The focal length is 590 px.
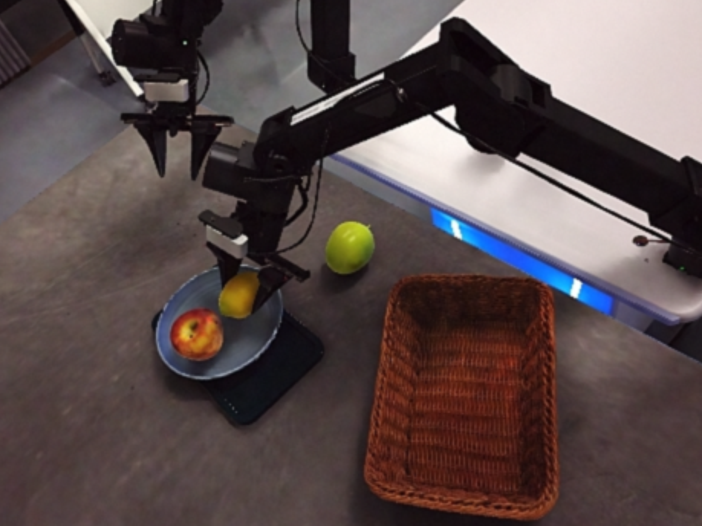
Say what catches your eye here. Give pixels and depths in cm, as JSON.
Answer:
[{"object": "yellow lemon", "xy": [240, 300], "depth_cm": 81.3}, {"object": "brown wicker basket", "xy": [519, 476], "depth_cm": 66.0}, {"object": "green fruit", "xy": [347, 240], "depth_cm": 84.5}]

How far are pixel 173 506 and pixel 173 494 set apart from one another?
1.6cm

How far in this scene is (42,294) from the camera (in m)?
1.03

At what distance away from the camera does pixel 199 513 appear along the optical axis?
2.351ft

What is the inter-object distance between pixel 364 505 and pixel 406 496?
0.281 ft

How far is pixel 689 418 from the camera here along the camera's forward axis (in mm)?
673

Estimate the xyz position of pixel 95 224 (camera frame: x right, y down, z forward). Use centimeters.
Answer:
(-49.5, -7.6, 111.6)

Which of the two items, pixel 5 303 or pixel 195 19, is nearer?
pixel 195 19

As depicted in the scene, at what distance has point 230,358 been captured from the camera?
2.741 ft

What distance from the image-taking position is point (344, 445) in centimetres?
73.3

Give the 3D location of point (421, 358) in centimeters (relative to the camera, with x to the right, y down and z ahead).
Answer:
(9.0, 12.4, 77.2)

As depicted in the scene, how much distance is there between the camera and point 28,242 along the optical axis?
44.46 inches

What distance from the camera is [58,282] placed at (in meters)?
1.04

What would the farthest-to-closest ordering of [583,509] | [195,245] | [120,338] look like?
[195,245]
[120,338]
[583,509]

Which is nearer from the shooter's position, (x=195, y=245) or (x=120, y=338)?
(x=120, y=338)

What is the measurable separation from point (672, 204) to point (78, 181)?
3.530ft

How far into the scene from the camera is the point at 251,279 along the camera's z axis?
2.725 ft

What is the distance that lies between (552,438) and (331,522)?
26.5 centimetres
